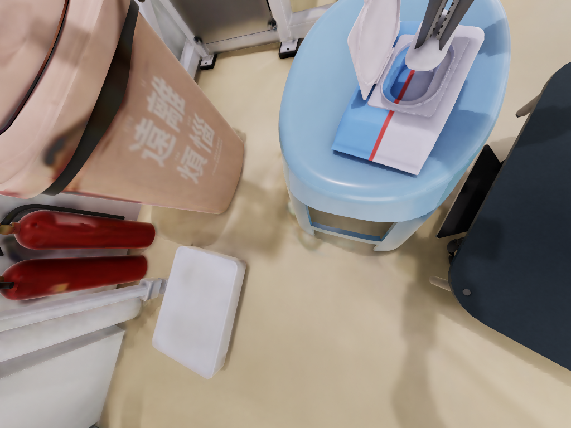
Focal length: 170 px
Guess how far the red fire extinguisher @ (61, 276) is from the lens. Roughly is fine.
61cm
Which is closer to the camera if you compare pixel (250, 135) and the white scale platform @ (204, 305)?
the white scale platform @ (204, 305)
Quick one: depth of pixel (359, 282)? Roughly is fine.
58cm
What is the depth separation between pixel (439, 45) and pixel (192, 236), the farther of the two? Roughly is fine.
69cm
